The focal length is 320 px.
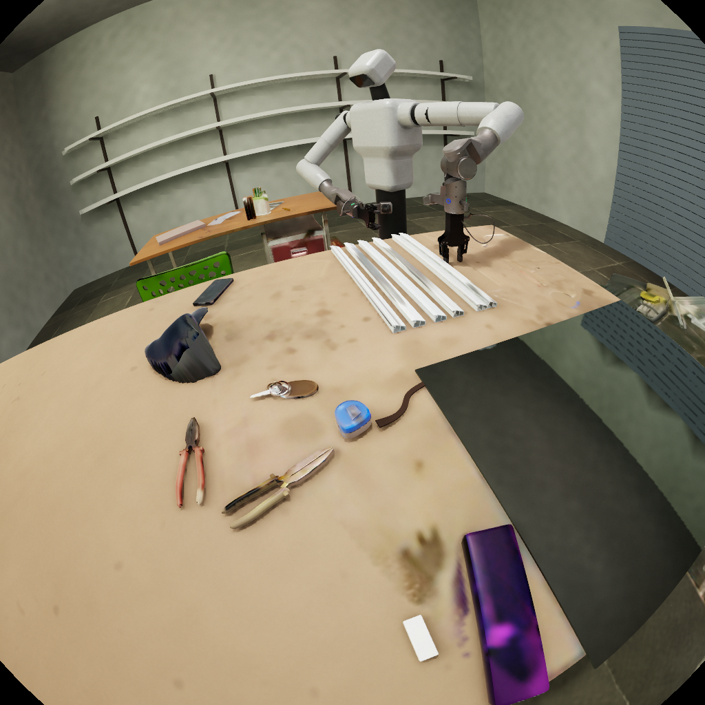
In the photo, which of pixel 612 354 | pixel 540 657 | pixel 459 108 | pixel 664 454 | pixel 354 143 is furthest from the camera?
pixel 354 143

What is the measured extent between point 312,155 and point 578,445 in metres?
1.440

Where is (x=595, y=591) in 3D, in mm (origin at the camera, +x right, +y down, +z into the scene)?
(274, 269, 217)

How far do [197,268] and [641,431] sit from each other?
4.183ft

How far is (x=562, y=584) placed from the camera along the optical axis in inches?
9.35

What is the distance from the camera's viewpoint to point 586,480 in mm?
330

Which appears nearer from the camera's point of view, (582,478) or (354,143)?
(582,478)

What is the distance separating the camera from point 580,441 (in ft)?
1.237

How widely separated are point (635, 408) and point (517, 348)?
0.254 metres

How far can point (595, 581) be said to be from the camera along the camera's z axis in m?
0.226

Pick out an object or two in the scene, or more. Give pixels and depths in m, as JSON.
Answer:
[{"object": "green plastic chair", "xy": [221, 258], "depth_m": 1.044}, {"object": "long nosed pliers", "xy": [301, 467], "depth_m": 0.403}, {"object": "dark purple case", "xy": [507, 676], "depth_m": 0.163}, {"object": "dark blue cap", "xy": [180, 350], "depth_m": 0.558}, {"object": "white profile", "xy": [437, 260], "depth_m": 0.832}, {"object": "small white block", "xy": [427, 650], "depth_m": 0.212}]

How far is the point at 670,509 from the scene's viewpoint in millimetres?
252

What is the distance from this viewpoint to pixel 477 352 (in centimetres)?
55.2

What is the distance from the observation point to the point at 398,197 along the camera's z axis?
121.9cm

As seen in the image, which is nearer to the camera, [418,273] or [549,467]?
[549,467]

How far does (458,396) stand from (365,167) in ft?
3.622

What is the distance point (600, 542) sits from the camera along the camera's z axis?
261 millimetres

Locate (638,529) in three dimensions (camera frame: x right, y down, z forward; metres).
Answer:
(0.368, 0.227, 0.253)
